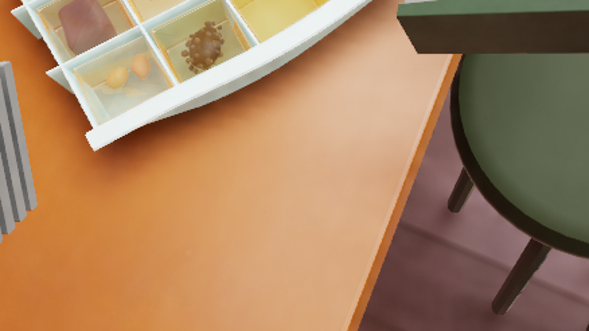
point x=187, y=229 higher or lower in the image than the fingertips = lower
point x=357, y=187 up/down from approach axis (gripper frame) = 69mm down
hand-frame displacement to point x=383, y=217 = 22mm right; 78mm down; 133mm forward
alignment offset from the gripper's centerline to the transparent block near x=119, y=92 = 79mm left; 36mm down
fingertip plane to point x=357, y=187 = 142mm
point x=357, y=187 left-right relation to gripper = right
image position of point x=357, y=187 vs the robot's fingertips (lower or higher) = lower
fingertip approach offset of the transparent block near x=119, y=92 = 156mm
